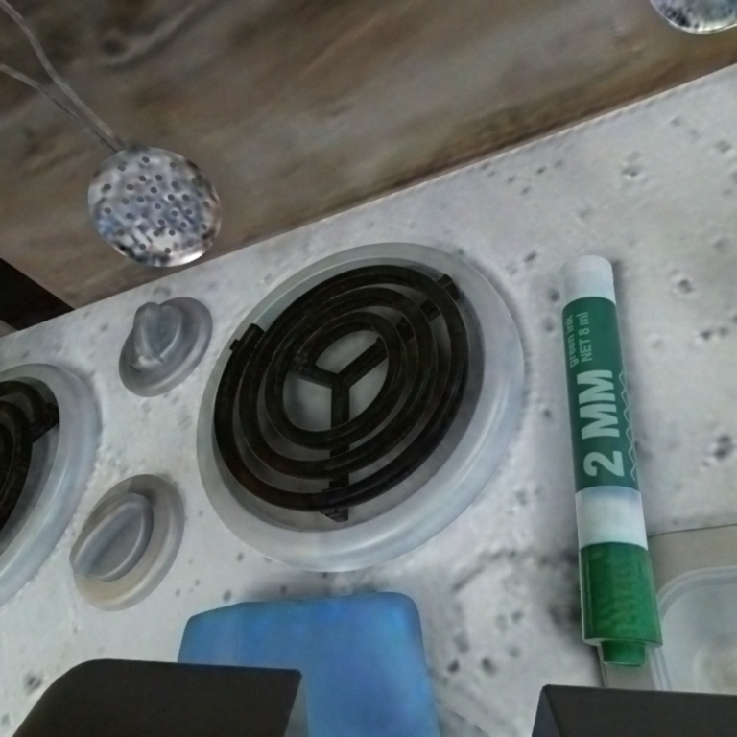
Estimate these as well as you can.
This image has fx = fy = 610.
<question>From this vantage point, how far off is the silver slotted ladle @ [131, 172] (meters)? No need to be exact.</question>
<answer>0.22</answer>
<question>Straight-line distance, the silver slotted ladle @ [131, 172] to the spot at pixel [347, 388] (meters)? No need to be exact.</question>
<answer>0.11</answer>
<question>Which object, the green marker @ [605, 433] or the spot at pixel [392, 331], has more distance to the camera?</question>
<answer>spot at pixel [392, 331]</answer>
